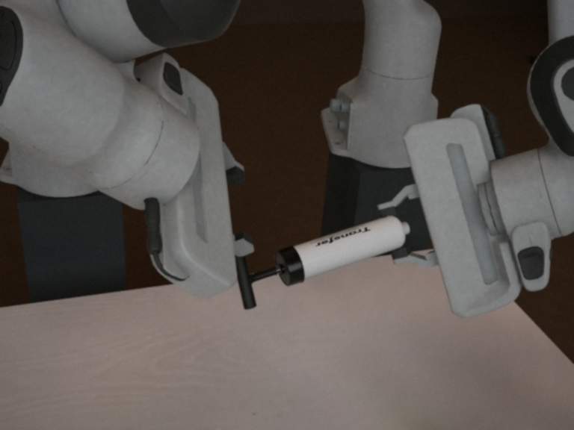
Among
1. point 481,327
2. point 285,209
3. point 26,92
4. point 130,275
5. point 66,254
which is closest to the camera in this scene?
point 26,92

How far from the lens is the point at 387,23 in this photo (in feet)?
3.770

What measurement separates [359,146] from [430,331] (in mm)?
348

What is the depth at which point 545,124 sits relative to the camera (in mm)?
744

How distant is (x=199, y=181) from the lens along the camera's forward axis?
0.676m

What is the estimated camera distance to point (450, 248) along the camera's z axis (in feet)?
2.634

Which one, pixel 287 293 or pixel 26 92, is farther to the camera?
pixel 287 293

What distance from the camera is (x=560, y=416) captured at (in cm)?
91.2

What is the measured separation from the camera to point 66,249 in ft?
3.801

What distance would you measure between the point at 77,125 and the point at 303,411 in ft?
1.551

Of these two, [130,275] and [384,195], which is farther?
[130,275]

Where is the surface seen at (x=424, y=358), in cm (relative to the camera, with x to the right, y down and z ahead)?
(16.7, 17.4, 98.1)

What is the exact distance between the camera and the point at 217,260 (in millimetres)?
650

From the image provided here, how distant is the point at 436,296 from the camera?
108.9cm

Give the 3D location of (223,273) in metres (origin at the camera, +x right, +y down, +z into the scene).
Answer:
(-0.051, 0.047, 0.651)

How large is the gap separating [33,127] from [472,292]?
46.1 centimetres

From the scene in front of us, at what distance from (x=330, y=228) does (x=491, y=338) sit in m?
0.438
